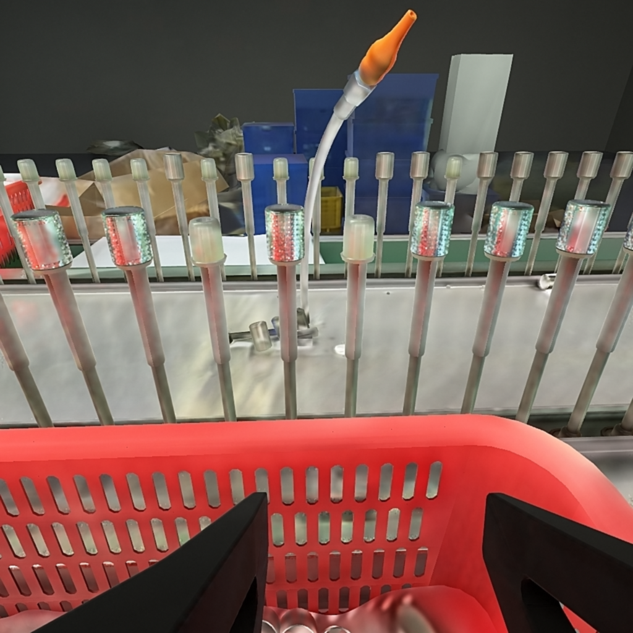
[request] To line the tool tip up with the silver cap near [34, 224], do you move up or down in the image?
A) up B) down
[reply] A) up
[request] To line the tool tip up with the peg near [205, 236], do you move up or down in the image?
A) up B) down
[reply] A) up
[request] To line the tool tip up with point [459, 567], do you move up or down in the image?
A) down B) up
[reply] A) down
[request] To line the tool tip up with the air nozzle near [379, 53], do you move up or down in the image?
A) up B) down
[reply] A) up
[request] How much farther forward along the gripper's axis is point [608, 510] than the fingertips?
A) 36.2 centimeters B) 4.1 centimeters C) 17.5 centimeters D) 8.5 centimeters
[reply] D) 8.5 centimeters
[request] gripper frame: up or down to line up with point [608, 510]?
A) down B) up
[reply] A) down
